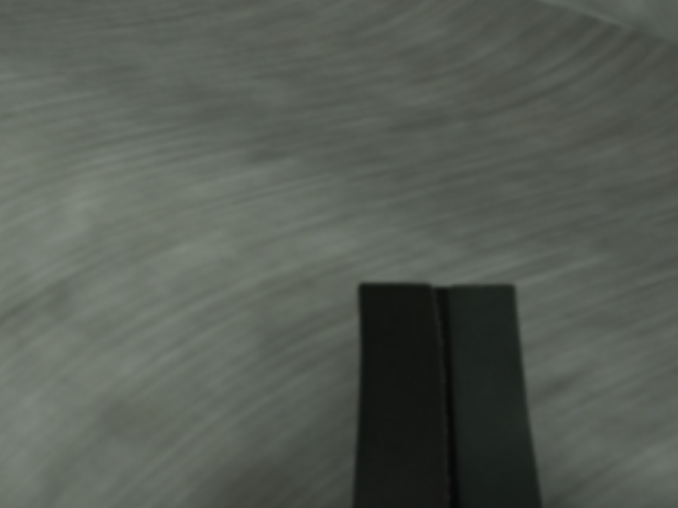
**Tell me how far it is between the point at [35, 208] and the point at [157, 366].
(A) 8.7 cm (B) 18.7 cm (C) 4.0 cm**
(C)

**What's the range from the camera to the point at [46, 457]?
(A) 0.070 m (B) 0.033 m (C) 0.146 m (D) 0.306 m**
(C)

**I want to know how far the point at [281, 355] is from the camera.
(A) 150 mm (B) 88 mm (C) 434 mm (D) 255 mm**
(A)

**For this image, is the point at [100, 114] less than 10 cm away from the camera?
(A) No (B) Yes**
(A)

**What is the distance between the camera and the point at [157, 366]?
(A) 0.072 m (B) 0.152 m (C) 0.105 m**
(B)

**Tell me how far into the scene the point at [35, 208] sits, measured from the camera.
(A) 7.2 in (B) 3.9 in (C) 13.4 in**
(A)

